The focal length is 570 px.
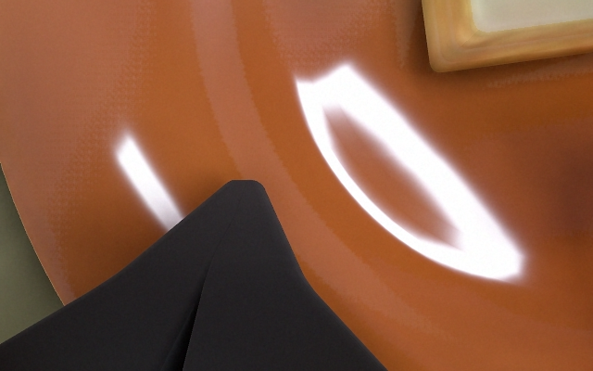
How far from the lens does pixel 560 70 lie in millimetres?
105

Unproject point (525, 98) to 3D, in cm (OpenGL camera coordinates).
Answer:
(4.3, 1.6, -10.6)

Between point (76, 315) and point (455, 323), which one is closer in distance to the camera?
point (76, 315)

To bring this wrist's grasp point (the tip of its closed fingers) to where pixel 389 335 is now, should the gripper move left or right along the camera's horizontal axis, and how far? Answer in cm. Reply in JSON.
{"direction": "right", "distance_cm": 2.3}

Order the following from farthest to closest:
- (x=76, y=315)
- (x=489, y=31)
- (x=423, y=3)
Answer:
(x=423, y=3), (x=489, y=31), (x=76, y=315)

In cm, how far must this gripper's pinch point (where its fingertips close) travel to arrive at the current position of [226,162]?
2.3

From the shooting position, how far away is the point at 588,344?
0.104 m

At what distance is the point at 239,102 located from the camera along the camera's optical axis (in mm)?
103

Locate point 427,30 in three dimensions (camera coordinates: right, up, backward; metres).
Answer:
(0.024, 0.028, -0.103)

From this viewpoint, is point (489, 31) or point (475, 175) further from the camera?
point (475, 175)

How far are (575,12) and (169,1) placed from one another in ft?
0.213

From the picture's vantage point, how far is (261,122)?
4.11 inches

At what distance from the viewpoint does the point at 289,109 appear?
0.106m

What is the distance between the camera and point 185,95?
10.0 cm

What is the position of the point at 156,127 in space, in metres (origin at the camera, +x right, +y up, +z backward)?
(-0.024, 0.010, -0.098)

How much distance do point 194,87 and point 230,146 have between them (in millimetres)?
12

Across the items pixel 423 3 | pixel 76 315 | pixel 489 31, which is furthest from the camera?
pixel 423 3

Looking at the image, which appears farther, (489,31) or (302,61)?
(302,61)

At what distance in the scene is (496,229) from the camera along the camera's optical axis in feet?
0.347

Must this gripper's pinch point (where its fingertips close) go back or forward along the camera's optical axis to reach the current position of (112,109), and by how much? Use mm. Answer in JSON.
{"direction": "forward", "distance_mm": 18}

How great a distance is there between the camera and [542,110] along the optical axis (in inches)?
4.16

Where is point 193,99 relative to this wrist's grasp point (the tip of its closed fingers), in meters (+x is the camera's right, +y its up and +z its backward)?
(-0.011, 0.020, -0.021)

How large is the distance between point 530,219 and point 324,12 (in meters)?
0.054

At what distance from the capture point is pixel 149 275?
0.043 meters

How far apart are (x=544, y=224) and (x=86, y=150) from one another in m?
0.083

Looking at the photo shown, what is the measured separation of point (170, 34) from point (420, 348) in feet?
0.231

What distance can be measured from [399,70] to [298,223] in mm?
34
